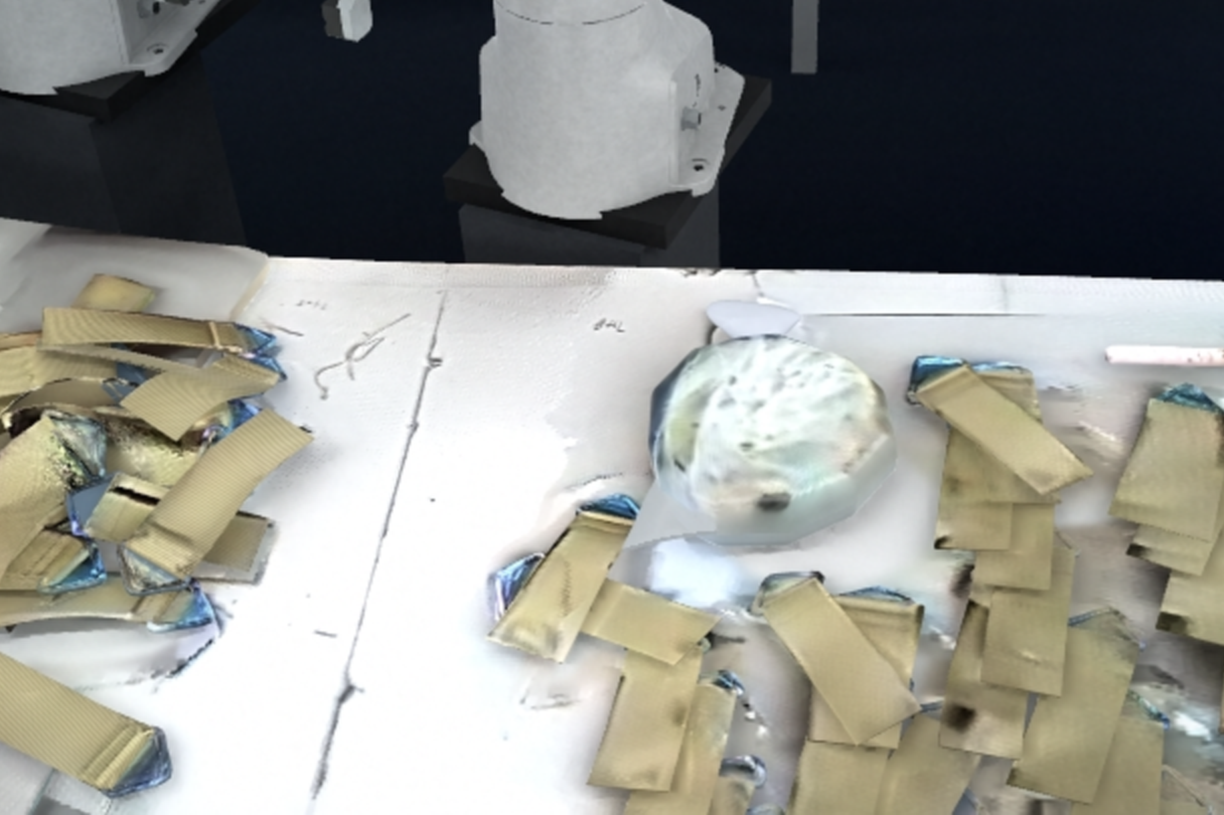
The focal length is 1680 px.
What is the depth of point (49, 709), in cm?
83.5
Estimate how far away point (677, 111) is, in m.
1.136
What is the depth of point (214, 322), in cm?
106.3
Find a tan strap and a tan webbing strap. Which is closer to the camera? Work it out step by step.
Tan strap: at (633, 731), depth ≈ 82.7 cm
Tan webbing strap: at (200, 526), depth ≈ 91.6 cm
Depths: 82.7 < 91.6
Closer: tan strap
